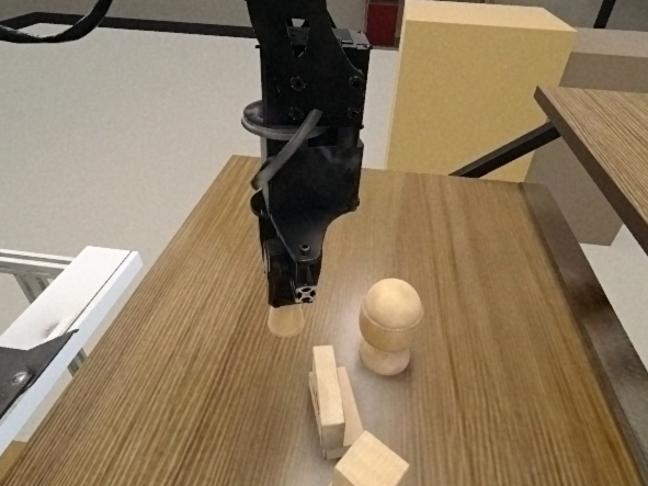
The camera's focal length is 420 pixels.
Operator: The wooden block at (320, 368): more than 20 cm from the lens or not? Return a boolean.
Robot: True
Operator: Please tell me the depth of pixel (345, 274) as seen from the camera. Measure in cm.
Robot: 43.0
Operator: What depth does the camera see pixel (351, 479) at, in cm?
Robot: 22.0
